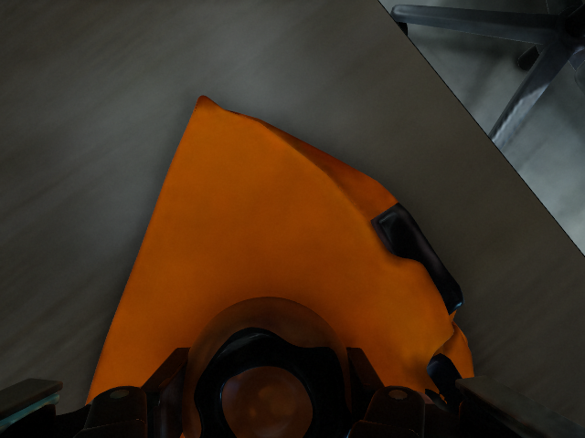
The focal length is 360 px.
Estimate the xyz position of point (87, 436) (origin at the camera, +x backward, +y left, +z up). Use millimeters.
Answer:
(-62, 35, -37)

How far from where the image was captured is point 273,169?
13.9 cm

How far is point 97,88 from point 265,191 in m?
0.092

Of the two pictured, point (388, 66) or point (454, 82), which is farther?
point (454, 82)

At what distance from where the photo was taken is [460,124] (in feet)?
0.518

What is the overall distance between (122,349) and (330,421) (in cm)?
8.7

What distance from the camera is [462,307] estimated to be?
15.5cm

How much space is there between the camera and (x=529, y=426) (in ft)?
0.219

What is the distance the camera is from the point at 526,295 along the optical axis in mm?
155

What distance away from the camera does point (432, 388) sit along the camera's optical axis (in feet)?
0.443

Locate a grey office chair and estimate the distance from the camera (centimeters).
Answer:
(558, 44), 69.0 centimeters

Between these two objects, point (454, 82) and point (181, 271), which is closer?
point (181, 271)

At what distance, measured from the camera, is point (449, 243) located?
0.512ft

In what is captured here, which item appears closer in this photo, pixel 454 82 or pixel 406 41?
pixel 406 41

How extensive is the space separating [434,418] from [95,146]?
0.529 feet

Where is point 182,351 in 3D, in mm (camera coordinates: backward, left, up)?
(-123, 38, -45)

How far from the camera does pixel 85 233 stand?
15.7 centimetres

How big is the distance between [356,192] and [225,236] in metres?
0.053
